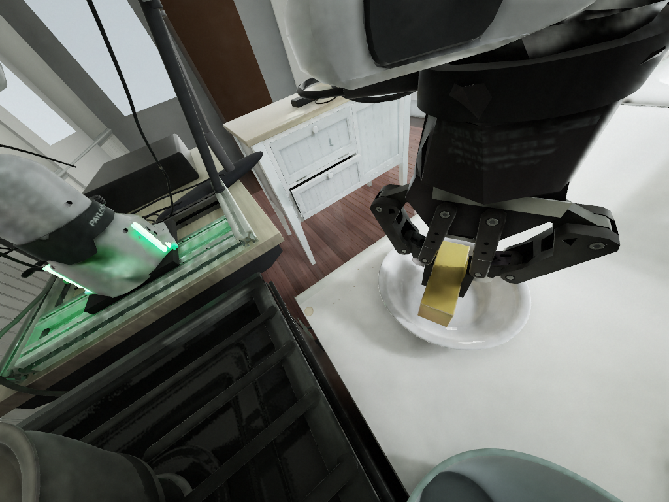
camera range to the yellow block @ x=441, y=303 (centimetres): 17.5
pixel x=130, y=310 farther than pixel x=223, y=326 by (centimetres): 12.6
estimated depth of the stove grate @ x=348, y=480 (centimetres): 13.9
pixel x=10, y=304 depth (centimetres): 70.2
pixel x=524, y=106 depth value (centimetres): 6.5
